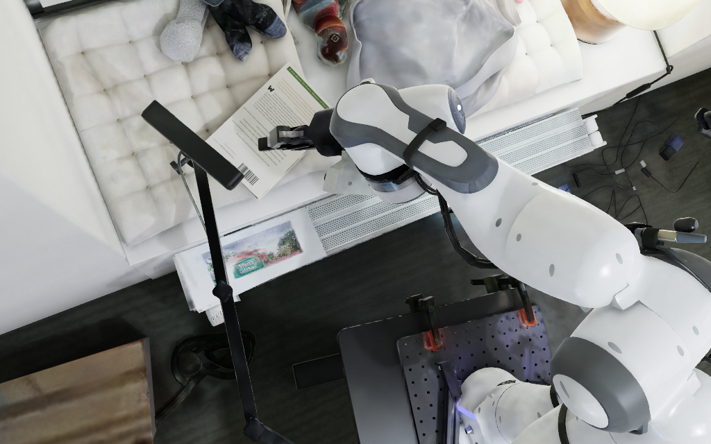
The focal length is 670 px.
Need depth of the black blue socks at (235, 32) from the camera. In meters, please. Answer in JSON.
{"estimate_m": 1.21}
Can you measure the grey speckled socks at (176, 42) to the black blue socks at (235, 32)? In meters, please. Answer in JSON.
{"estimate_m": 0.11}
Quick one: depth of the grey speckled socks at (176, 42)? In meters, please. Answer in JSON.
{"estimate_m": 1.16}
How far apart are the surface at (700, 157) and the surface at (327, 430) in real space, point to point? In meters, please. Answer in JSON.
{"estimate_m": 1.62}
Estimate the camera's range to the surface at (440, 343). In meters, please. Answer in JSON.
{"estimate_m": 1.29}
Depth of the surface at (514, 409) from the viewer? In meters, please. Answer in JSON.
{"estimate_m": 1.09}
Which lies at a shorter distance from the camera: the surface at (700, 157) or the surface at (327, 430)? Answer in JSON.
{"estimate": "surface at (327, 430)"}
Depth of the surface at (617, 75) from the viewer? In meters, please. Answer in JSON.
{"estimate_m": 1.48}
